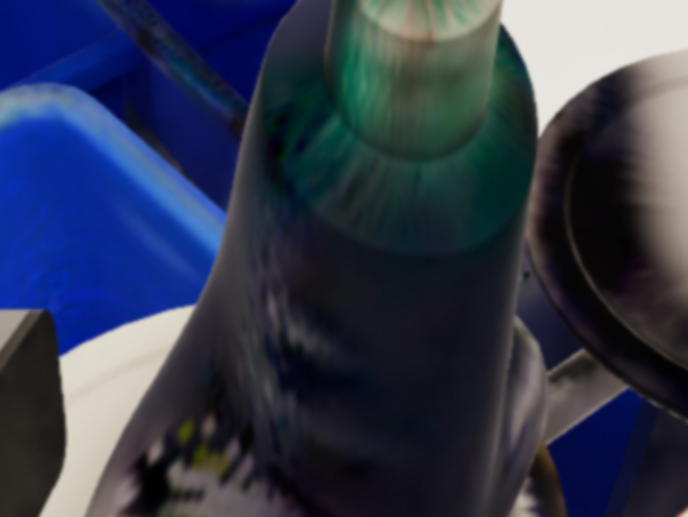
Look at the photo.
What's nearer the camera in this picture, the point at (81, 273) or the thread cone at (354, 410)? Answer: the thread cone at (354, 410)
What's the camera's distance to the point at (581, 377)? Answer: about 28.8 centimetres
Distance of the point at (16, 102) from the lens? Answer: about 106.7 centimetres
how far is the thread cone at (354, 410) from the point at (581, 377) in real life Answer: about 12.4 centimetres
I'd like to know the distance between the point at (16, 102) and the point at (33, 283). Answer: about 20.0 centimetres
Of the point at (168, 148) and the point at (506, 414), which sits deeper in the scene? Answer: the point at (168, 148)
